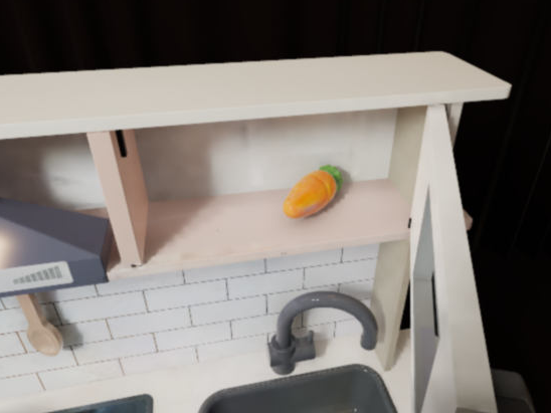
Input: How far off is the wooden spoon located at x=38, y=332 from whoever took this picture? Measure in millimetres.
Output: Looks like 502mm.
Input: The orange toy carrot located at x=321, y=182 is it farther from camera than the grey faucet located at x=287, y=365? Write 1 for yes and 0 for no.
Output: 0
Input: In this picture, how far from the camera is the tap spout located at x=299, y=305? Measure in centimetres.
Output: The tap spout located at x=299, y=305 sits about 52.4cm away.
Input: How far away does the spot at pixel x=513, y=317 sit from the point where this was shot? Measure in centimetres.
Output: I'd estimate 136.8cm.
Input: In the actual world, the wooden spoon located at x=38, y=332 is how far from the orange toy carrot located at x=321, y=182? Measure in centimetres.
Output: Roughly 35.8cm in a straight line.
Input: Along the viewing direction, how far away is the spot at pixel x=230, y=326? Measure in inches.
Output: Approximately 23.0in.
